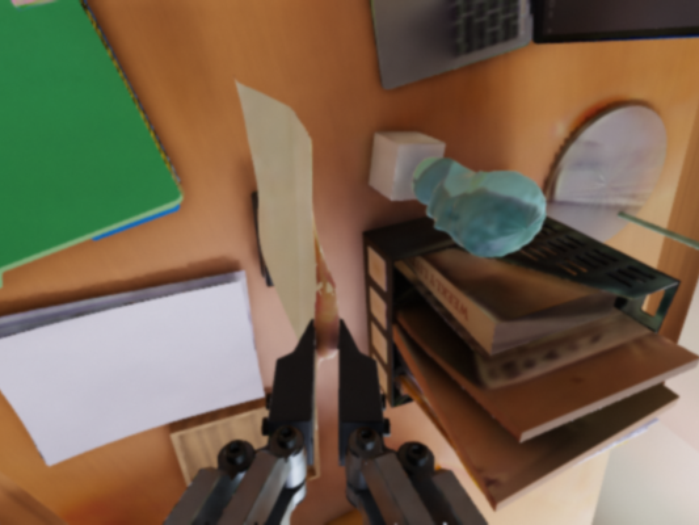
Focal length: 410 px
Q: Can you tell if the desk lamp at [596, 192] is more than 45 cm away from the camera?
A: Yes
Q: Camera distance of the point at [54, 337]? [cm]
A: 46.3 cm
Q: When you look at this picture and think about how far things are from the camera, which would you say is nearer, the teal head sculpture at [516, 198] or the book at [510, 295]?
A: The teal head sculpture
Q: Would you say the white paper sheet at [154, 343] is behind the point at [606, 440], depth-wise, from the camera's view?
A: Yes
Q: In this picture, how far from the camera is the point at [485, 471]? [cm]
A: 40.5 cm
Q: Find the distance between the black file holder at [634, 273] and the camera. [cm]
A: 47.0 cm
